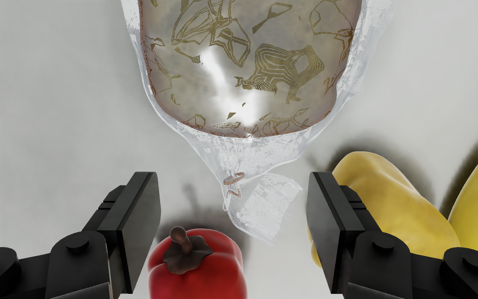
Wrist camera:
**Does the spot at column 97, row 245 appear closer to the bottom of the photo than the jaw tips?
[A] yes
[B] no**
A

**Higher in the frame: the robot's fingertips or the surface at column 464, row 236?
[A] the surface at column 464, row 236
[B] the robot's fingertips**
B

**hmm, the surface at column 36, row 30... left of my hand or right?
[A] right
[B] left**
B

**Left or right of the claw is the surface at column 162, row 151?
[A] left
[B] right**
A

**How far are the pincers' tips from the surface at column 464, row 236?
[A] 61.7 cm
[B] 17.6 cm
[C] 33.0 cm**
B

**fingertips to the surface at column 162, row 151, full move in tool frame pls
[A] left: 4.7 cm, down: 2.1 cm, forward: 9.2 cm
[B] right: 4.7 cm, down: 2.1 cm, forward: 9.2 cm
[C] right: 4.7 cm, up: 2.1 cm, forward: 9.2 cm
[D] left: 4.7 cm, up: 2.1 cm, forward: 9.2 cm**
A

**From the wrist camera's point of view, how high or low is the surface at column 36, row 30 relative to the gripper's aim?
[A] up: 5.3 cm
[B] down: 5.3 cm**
A

